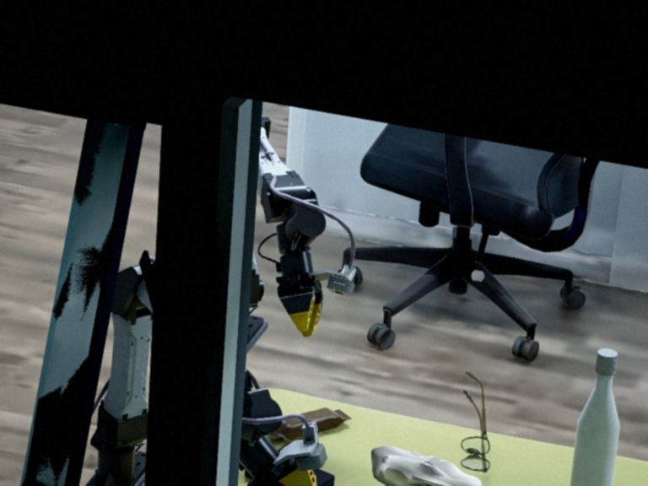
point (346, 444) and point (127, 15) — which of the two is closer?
point (127, 15)

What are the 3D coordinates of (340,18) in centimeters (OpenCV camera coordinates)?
(2.0, -27.9, 295.9)

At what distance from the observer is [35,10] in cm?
308.4

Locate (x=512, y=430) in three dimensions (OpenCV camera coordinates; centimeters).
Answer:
(47.8, 47.6, 605.2)

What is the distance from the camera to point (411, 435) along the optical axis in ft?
14.30

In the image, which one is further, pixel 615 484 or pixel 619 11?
pixel 615 484

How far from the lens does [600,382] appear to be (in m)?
3.96

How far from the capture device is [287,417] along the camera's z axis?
144.34 inches

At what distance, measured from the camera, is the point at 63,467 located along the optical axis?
3.12 metres

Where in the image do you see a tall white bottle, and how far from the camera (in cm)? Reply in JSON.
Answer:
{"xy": [597, 470], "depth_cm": 400.0}

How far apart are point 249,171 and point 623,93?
0.55 metres

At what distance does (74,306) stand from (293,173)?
1.24 metres

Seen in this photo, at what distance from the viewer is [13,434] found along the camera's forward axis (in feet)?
19.13

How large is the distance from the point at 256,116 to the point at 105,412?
100.6cm

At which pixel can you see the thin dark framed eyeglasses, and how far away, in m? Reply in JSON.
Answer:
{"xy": [477, 445], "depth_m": 4.331}

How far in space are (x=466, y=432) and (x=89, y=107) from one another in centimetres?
151.8

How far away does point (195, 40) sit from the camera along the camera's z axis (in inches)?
119.30

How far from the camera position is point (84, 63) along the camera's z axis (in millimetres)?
3079

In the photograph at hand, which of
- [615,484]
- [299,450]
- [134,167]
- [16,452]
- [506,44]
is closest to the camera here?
[506,44]
